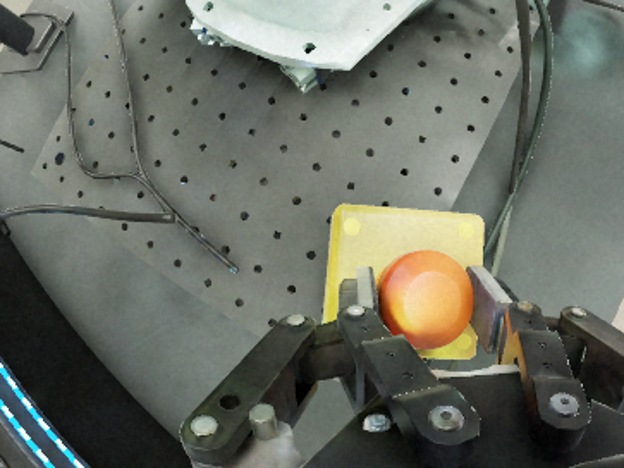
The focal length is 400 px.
distance from camera to point 401,262? Tell me briefly. Looks like 14.8 centimetres.
Which of point 251,123 and point 619,336 is the camera farther from? Answer in a sentence. It would be point 251,123.
What's the depth of point 289,98 in this frame? Tell me briefly. Approximately 26.0 centimetres.
I'd like the distance from the camera to point 195,197. Tell me briefly. 26.3 centimetres or so.
Calculate the distance from point 619,336 to point 354,126. Answer in a sentence. The distance is about 20.3 centimetres.
